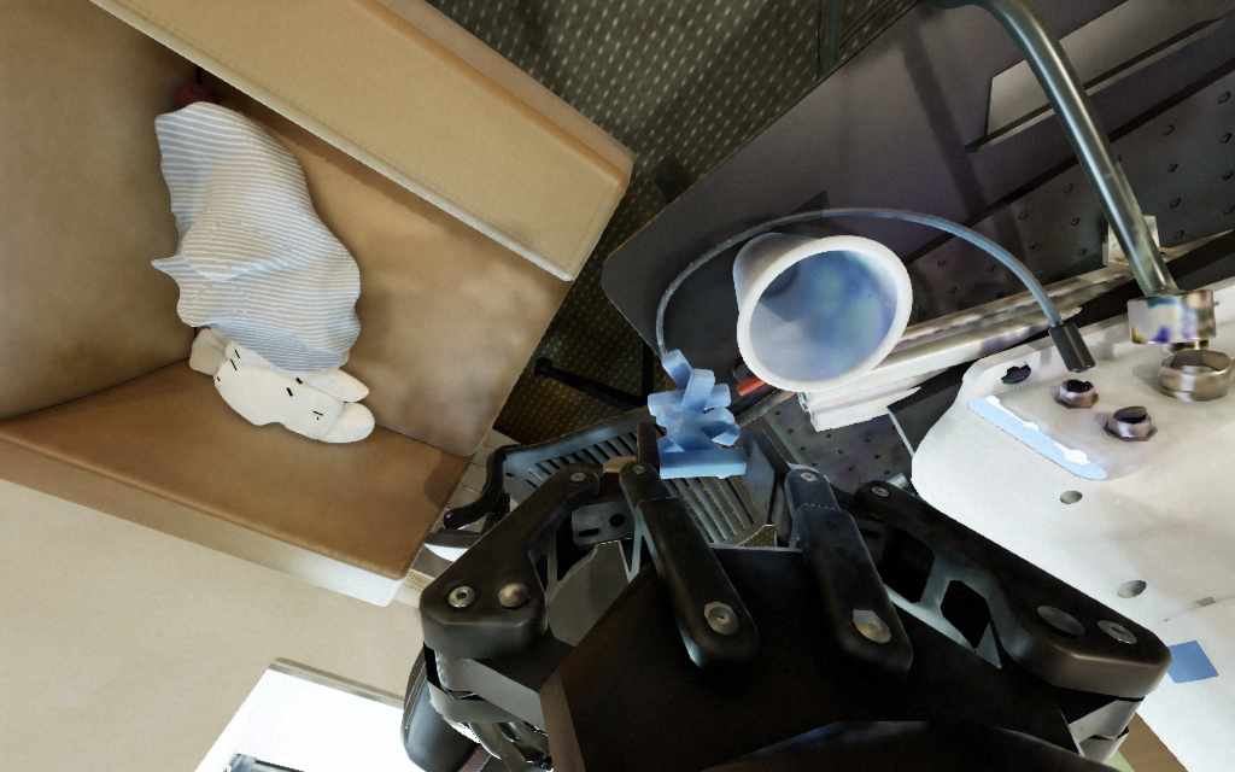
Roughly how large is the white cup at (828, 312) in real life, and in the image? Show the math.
Physical span ≈ 8.6 cm
Edges: (739, 312), (910, 312)
Span in the image = 910 − 739 = 171 px
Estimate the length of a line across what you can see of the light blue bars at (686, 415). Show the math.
Physical span ≈ 3.2 cm
Edges: (656, 421), (727, 409)
Span in the image = √((727 − 656)² + (421 − 409)²) = 72 px
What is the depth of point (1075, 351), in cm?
22.5
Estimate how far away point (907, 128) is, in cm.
25.5
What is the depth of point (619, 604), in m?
0.079
